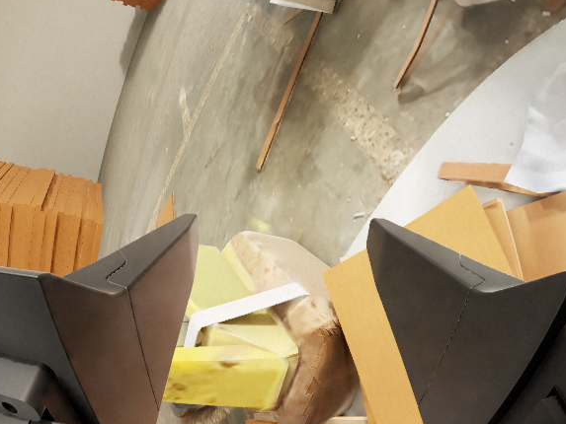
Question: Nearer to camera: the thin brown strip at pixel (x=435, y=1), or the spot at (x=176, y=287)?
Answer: spot at (x=176, y=287)

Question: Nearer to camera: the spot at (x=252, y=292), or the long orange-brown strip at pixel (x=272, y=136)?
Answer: spot at (x=252, y=292)

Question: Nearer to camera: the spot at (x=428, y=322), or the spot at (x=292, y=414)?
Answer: spot at (x=428, y=322)

